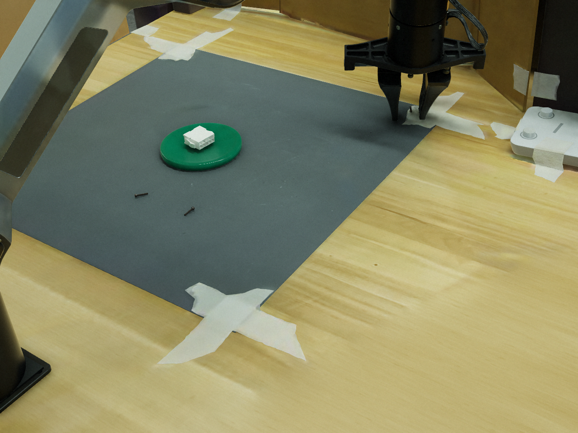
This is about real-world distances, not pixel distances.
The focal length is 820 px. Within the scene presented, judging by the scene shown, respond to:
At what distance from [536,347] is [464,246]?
0.129 m

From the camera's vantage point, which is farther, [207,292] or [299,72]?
[299,72]

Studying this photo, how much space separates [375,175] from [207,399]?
12.58 inches

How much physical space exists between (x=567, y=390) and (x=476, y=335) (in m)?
0.081

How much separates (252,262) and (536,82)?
0.387 meters

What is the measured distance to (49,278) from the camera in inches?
28.62

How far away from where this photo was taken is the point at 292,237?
0.752m

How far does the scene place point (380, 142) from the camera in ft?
2.867

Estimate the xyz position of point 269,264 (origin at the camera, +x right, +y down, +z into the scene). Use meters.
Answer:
(-0.017, 0.043, 0.722)

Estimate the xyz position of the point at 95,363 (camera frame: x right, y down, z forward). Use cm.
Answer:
(-15.2, 11.5, 64.0)

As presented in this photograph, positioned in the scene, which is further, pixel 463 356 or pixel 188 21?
pixel 188 21

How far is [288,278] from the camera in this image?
27.82 inches

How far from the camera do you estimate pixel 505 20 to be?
89.5 cm

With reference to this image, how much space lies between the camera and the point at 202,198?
31.94 inches

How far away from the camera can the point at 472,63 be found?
85.3cm

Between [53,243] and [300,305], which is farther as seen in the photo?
[53,243]

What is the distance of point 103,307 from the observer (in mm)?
692
